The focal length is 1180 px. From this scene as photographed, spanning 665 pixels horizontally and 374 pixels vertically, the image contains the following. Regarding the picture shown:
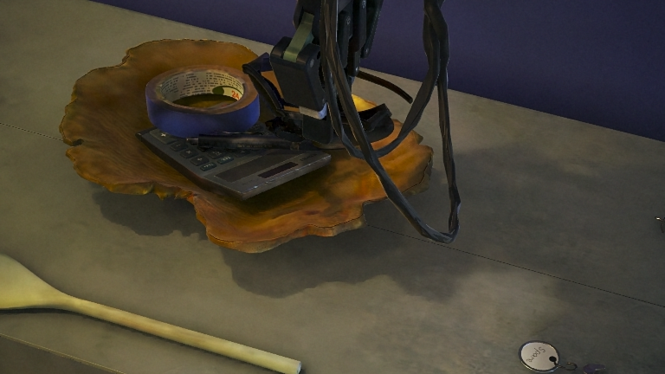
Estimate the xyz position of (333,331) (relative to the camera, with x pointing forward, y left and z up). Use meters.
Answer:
(0.880, -0.001, -0.107)

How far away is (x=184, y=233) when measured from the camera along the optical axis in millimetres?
955

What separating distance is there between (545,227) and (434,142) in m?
0.140

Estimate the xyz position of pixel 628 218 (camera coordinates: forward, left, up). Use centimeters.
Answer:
(100.5, -25.1, -2.7)

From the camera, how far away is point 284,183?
0.992 metres

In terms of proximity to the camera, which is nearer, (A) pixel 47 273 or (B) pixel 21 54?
(A) pixel 47 273

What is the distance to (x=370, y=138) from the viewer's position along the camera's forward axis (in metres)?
0.849

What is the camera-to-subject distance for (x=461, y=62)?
113.3cm

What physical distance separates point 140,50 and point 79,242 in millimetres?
217

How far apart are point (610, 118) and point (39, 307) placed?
0.560 m

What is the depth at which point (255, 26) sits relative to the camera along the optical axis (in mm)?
1182

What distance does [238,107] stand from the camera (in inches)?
39.09

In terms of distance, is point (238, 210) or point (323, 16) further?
point (238, 210)

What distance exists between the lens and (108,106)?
3.347 ft

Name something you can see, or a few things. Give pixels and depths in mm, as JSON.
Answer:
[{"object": "blue tape roll", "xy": [178, 80], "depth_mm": 1045}, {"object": "white key tag", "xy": [540, 359], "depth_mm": 869}, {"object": "wooden spoon", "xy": [24, 293], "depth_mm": 879}]

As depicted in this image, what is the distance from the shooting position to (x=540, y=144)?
1.080 metres

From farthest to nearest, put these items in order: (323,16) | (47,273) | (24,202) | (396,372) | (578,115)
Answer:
(578,115) > (24,202) > (47,273) > (396,372) > (323,16)

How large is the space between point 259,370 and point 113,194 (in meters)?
0.229
